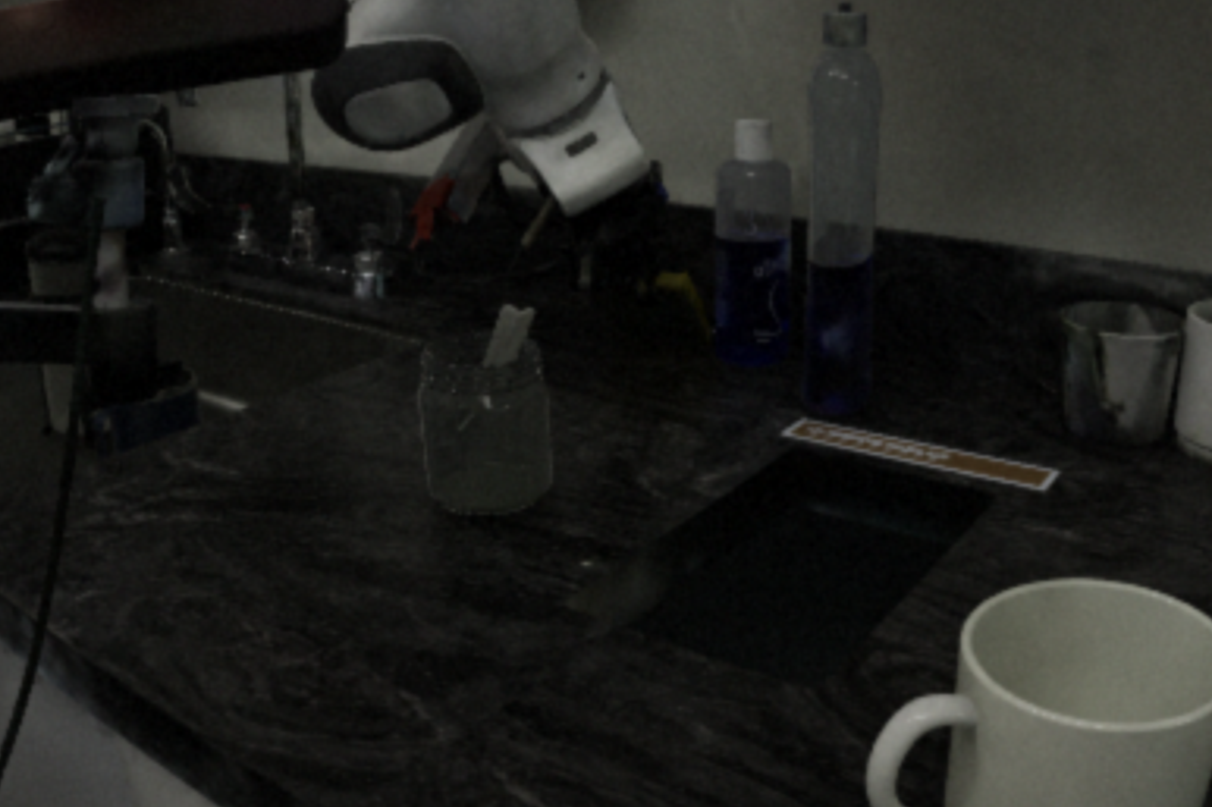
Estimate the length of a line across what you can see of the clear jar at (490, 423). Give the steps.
Real size ≈ 7.1 cm
Opposite edges: (421, 427), (549, 420)
Size in the image = √((549 - 421)² + (427 - 420)²) = 128 px
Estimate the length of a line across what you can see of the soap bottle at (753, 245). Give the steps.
Real size ≈ 15.5 cm
Opposite edges: (751, 366), (755, 160)
Size in the image = √((755 - 751)² + (366 - 160)²) = 206 px
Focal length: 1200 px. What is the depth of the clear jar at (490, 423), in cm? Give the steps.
Depth = focal length × real size / size in the image = 1200 × 7.1 / 128 = 66.6 cm
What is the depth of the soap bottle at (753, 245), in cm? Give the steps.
Depth = focal length × real size / size in the image = 1200 × 15.5 / 206 = 90.3 cm
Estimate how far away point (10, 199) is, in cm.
117.5
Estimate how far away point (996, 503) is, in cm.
66.7
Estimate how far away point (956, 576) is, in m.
0.59
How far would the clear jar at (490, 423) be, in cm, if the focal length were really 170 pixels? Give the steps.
Depth = focal length × real size / size in the image = 170 × 7.1 / 128 = 9.4 cm
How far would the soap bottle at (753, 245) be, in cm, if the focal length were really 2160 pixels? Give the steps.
Depth = focal length × real size / size in the image = 2160 × 15.5 / 206 = 162.5 cm
